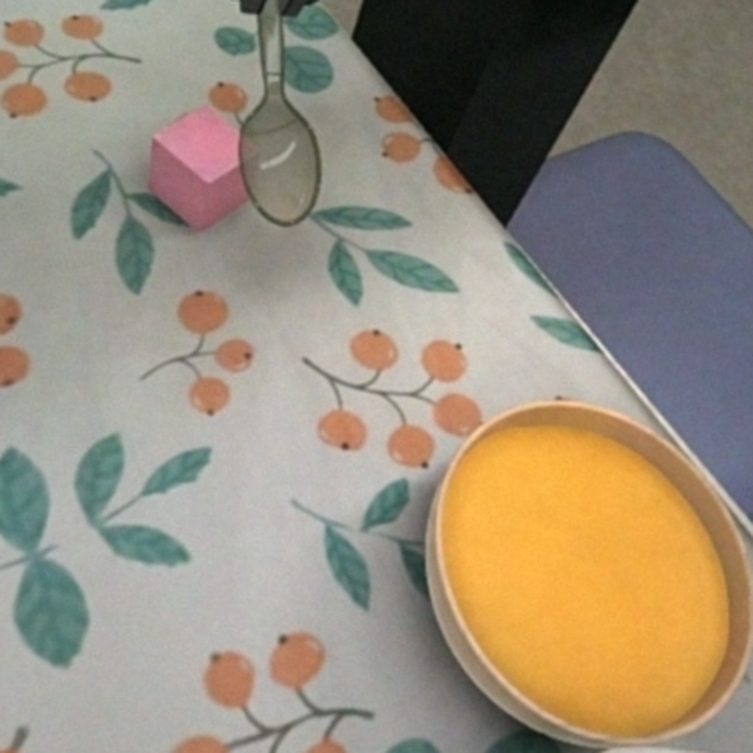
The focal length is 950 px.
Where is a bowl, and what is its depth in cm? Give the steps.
Location: (551, 560)
Endpoints: (591, 403), (591, 746)
Size in the image = 746 - 403 = 343 px
Physical size: about 12.1 cm
Depth = focal length * physical size / size in the image = 950 * 12.1 / 343 = 33.5 cm
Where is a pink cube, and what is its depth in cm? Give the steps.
Location: (192, 181)
Endpoints: (169, 124), (228, 213)
Size in the image = sqrt((228 - 169)^2 + (213 - 124)^2) = 107 px
Physical size: about 4.9 cm
Depth = focal length * physical size / size in the image = 950 * 4.9 / 107 = 43.5 cm
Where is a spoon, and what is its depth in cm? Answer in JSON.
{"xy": [272, 147], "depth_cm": 35.8}
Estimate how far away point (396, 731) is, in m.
0.33
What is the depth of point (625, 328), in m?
0.98
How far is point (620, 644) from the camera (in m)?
0.32
